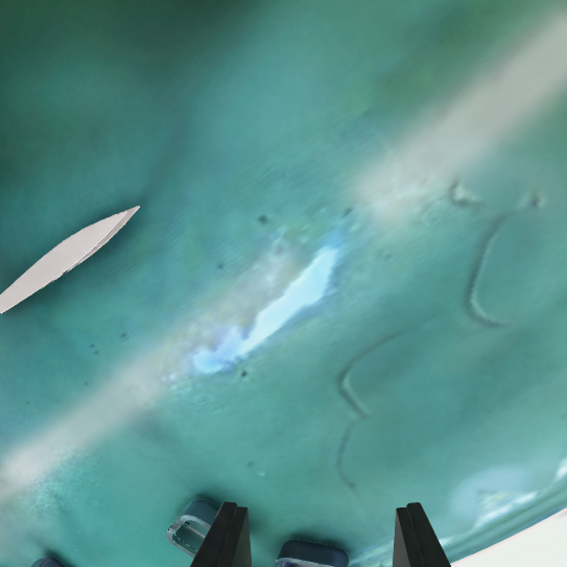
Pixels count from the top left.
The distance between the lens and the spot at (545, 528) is 0.176 meters.
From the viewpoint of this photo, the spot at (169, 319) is 0.187 meters away.
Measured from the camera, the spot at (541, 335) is 0.152 meters away.
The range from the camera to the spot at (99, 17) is 0.153 meters.
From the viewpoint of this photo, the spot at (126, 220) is 0.173 meters away.
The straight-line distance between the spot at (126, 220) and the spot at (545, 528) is 0.205 meters.
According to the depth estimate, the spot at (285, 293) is 0.170 meters from the camera.
